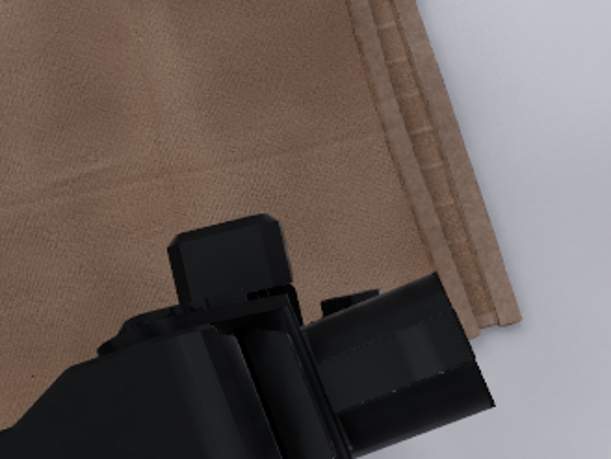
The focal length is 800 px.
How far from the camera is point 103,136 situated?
568 millimetres

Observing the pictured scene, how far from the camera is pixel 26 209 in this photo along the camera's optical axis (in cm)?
54.6

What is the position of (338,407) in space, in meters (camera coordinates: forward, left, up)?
(0.283, -0.012, -0.063)

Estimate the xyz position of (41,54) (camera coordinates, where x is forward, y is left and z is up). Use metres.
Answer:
(0.582, 0.193, 0.128)

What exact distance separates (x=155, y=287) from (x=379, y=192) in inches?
6.76

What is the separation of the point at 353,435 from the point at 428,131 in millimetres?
344

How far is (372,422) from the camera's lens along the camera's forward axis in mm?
294

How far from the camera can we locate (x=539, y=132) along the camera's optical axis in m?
0.614

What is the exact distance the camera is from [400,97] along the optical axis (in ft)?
1.988

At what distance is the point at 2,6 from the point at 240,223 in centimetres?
30.6

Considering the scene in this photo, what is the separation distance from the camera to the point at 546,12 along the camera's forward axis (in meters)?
0.645

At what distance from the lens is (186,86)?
586mm

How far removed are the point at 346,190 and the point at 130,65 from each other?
18.1 centimetres

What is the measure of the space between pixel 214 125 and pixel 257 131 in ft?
0.102

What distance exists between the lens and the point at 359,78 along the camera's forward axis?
0.600 m

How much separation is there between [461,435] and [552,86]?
0.268 meters

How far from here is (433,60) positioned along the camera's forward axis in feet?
2.014

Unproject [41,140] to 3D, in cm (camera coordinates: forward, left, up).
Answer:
(56.2, 18.8, 6.4)
